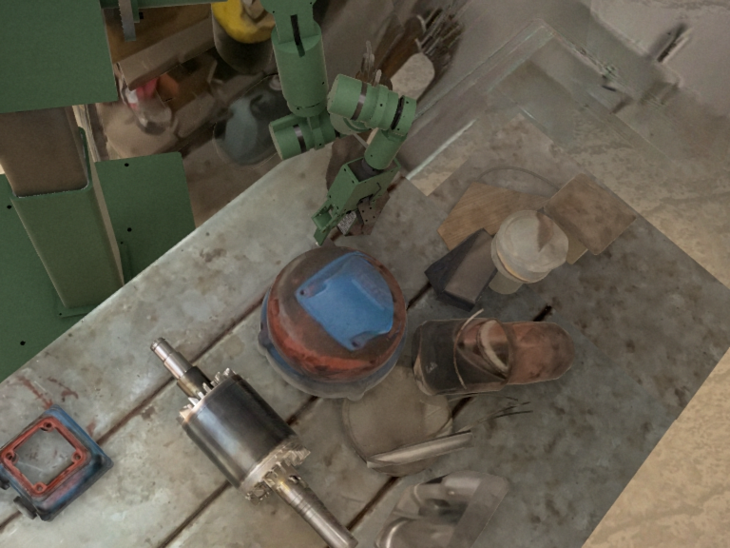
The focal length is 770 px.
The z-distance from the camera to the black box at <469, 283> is 1.41 m.
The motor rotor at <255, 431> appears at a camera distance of 1.17 m.
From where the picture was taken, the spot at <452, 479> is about 1.28 m away.
